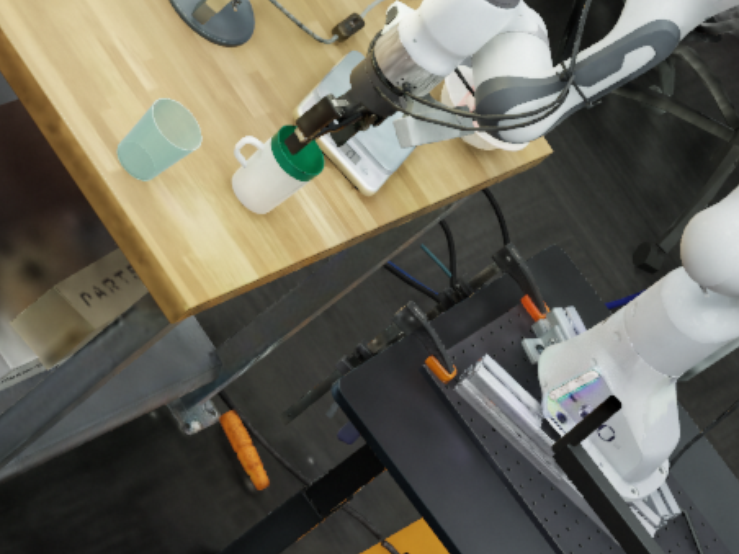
Question: Need depth of point 56,316 from the camera.
Answer: 4.65 metres

Question: How far is the teal cup near 152,138 from me, looking through this camera?
Answer: 4.16 metres

Question: Which is the more distant of point 700,234 and point 311,326?
Answer: point 311,326

Question: Tell me how far it is between the teal cup near 152,138 and point 26,249.
Answer: 0.68 metres

Question: Does the gap between the lens and point 319,165 exceed 8 metres?
Answer: no

